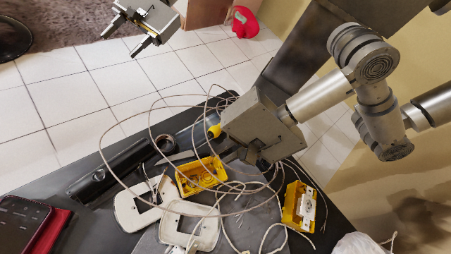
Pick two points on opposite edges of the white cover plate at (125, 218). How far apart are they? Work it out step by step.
Physical size ~ 8.1 cm
Edge pixels: (114, 203), (150, 223)
Size in the image = sqrt((150 - 114)**2 + (223 - 203)**2) = 41 px
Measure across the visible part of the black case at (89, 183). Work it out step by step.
Physical size ~ 4.9 cm
Edge pixels: (84, 176), (99, 196)
Size in the image = sqrt((99 - 84)**2 + (196 - 176)**2) = 25 px
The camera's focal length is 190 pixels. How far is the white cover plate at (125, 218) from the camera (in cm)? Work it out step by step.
Distance = focal length * physical size / size in the image = 190 * 8.1 / 41 = 37.5 cm
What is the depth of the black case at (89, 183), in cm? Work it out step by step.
Distance = focal length * physical size / size in the image = 190 * 4.9 / 25 = 37.2 cm
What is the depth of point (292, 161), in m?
0.571
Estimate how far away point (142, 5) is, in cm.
49.9
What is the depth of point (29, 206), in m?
0.315
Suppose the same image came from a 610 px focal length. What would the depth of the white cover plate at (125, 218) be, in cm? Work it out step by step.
Distance = focal length * physical size / size in the image = 610 * 8.1 / 41 = 120.5 cm
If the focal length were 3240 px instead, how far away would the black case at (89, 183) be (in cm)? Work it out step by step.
Distance = focal length * physical size / size in the image = 3240 * 4.9 / 25 = 635.0 cm
